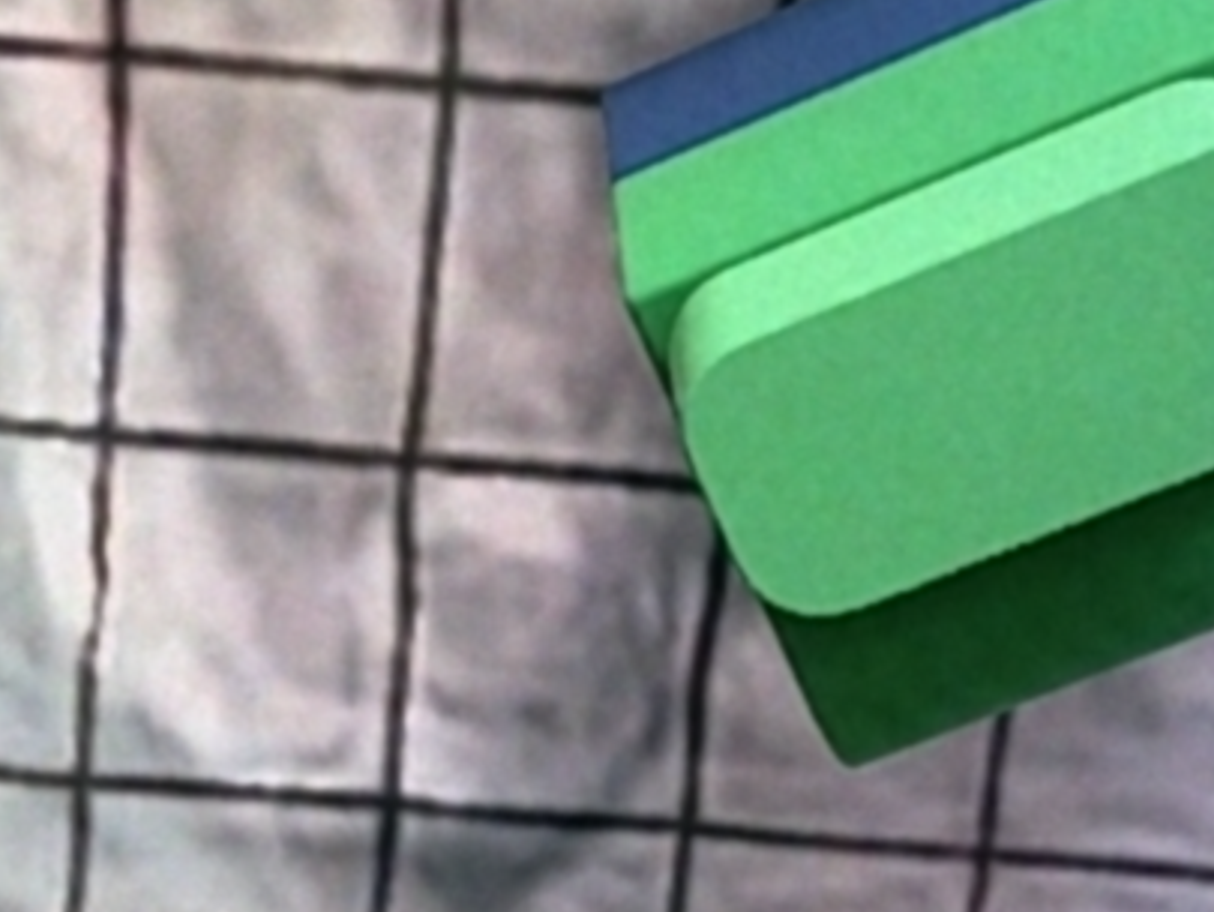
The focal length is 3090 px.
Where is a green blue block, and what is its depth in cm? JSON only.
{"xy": [891, 349], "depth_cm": 26.8}
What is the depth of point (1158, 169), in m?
0.261
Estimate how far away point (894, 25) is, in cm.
32.8
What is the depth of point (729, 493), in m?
0.273
